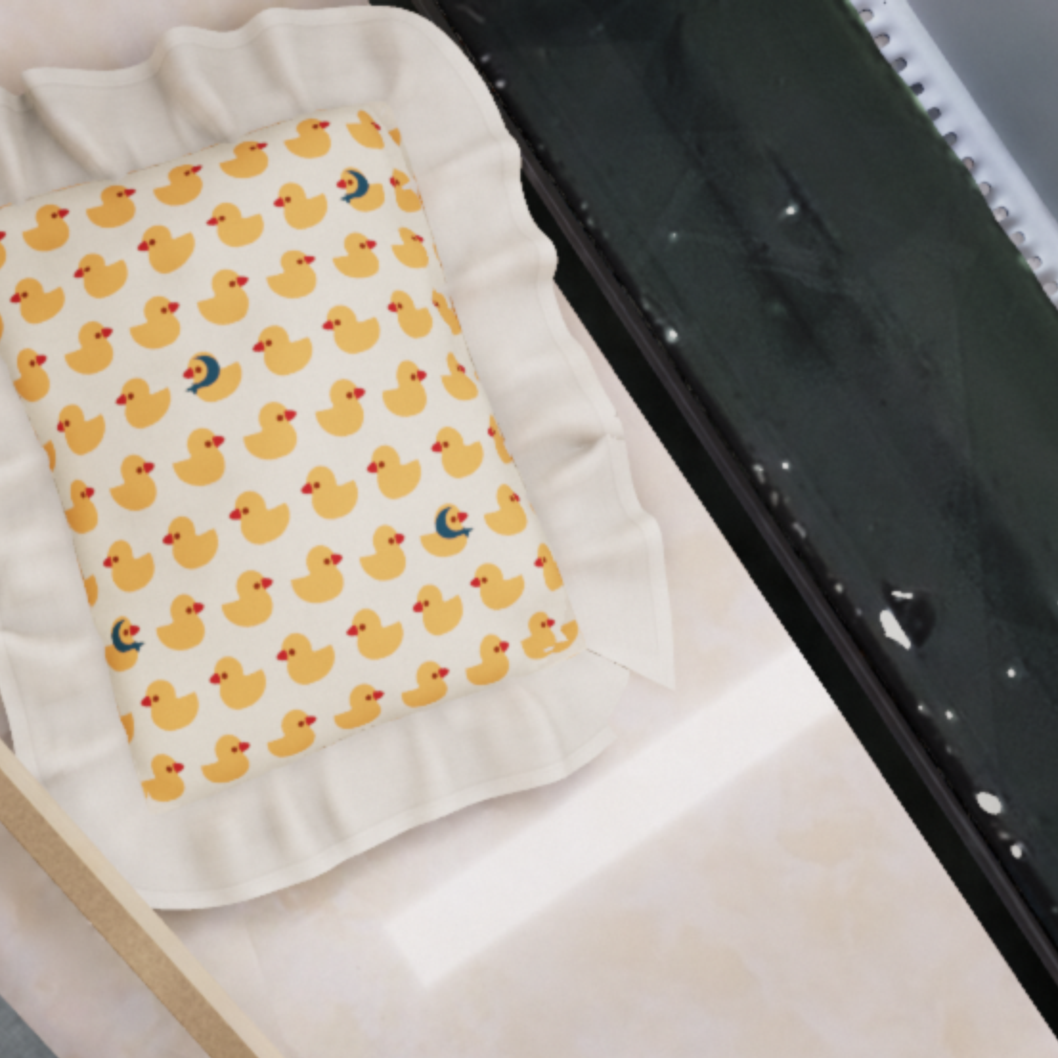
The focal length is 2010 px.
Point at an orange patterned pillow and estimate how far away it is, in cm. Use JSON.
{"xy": [226, 261], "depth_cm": 61.9}
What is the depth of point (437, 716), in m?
0.643
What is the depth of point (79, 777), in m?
0.627
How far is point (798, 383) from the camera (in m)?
0.670
